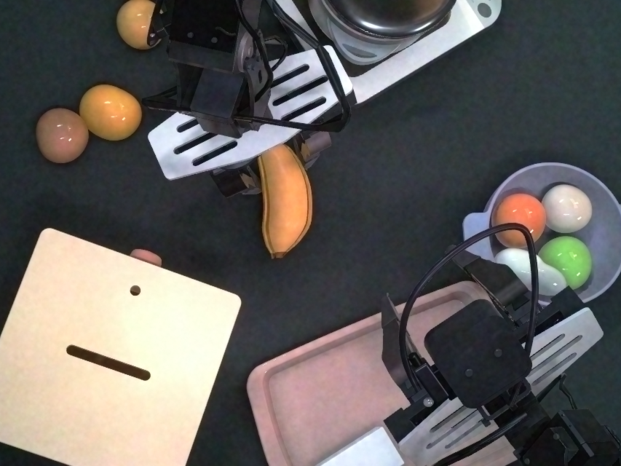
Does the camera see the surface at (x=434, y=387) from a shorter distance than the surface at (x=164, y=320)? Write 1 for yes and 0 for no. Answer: 1
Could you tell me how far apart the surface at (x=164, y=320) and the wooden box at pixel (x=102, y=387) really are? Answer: ~63 mm
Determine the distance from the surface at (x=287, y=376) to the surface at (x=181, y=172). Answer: About 200 mm.
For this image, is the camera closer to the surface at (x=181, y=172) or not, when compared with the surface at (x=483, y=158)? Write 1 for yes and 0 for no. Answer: 1
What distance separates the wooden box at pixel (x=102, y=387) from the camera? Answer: About 813 mm.
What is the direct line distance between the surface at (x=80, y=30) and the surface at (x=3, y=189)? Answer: About 146 mm apart.
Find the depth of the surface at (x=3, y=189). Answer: Maybe 933 mm.
